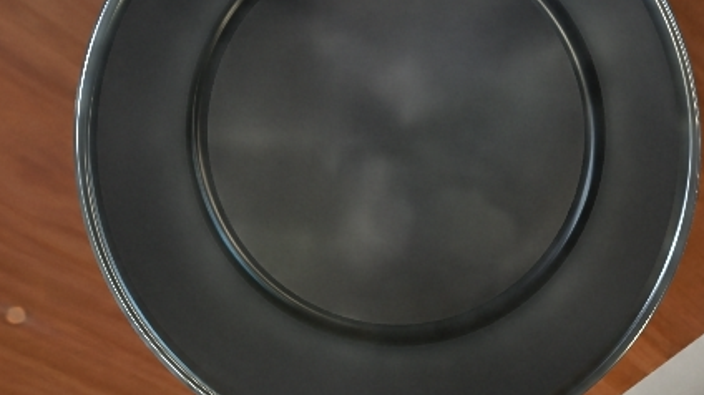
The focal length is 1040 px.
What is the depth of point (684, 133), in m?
0.16
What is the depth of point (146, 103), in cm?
18.6
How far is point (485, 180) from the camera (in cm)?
22.5
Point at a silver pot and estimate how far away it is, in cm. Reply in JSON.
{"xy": [324, 216], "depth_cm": 22.5}
